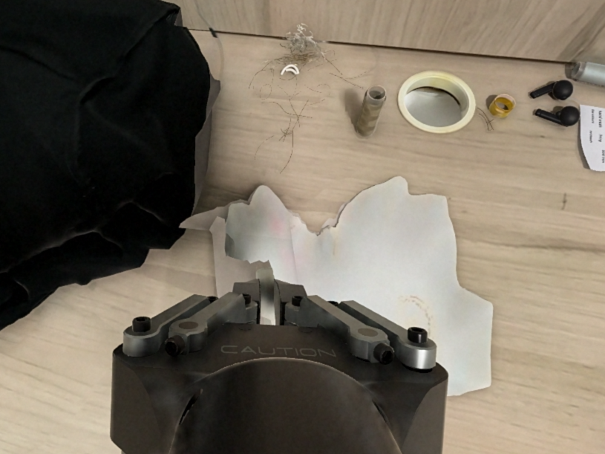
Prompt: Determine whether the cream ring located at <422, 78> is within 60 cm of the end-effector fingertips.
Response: yes

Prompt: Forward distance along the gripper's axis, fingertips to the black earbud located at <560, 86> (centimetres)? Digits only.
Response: 16.5

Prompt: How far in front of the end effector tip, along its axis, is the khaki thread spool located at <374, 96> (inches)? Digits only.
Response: 5.5

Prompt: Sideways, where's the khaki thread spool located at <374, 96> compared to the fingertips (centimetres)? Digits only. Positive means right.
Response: 9.9

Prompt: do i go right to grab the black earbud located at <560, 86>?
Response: yes

